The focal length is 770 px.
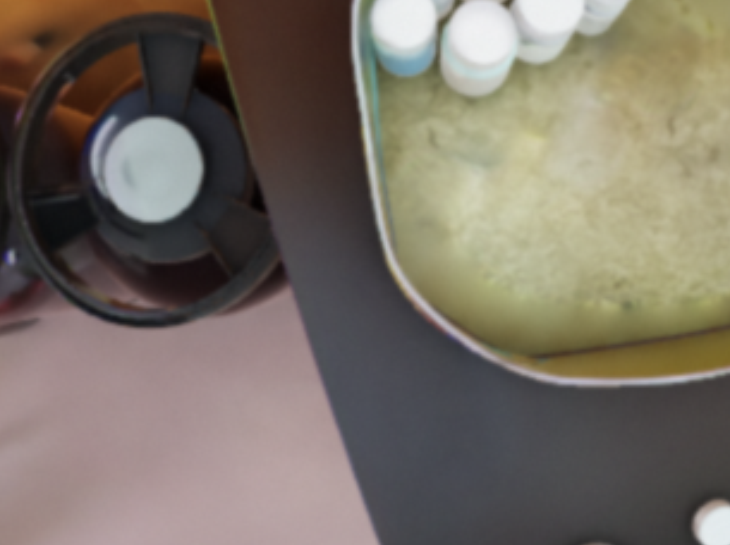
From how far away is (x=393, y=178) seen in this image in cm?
35.6

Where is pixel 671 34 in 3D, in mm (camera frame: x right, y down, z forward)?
(150, -114, 344)

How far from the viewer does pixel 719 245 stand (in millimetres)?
345

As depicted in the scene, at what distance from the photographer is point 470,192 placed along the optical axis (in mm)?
354

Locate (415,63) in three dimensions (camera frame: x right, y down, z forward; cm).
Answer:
(2.2, -9.2, 32.9)

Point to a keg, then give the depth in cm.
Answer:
[154,197], 54.5 cm

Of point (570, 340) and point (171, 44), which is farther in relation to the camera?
point (171, 44)

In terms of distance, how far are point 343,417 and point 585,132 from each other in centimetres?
17.7

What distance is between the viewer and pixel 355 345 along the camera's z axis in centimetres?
36.4

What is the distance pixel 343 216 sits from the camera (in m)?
0.36

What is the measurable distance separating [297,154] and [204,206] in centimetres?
21.3

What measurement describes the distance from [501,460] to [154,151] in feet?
1.10

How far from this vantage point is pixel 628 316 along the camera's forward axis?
34.9 centimetres

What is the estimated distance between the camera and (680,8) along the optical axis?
1.124 feet

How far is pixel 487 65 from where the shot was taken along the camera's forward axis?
299mm

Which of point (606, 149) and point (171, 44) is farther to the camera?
point (171, 44)

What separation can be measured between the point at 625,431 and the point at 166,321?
0.32 meters
